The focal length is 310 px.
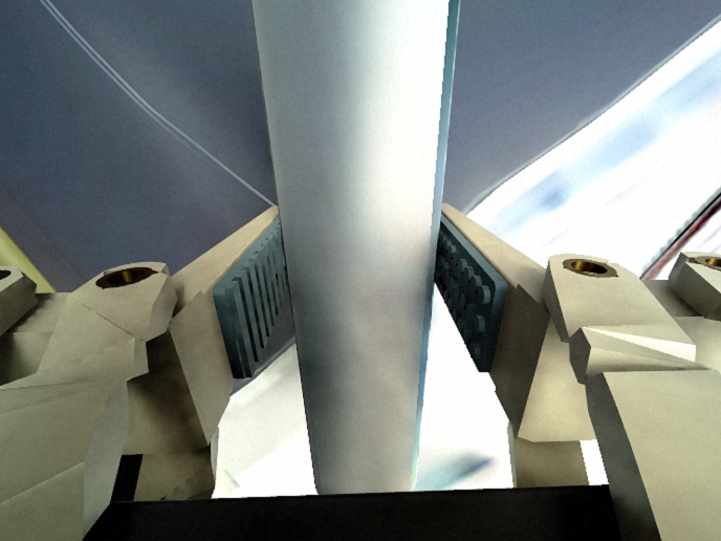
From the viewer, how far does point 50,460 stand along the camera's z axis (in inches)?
0.71

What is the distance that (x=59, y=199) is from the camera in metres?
0.215

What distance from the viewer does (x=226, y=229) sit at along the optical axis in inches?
7.99

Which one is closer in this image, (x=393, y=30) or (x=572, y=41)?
(x=393, y=30)

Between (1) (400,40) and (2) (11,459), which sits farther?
(1) (400,40)

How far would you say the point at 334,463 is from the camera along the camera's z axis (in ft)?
0.383

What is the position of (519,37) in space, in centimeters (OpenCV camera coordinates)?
(8.4, -12.4, 16.3)

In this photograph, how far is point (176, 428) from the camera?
0.147ft

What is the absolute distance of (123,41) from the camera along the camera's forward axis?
0.192 meters

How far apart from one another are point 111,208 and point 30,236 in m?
0.064

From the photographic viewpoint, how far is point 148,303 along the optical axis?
0.034 m

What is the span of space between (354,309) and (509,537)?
7.1 centimetres

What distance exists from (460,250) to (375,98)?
0.121 feet

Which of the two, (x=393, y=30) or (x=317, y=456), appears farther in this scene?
(x=317, y=456)

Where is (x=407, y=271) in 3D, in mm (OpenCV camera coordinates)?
(13, 0, 83)

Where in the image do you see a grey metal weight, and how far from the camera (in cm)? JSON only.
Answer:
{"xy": [370, 327], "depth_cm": 9.1}

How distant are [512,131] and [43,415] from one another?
203 millimetres

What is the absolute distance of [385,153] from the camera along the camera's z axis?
2.77 inches
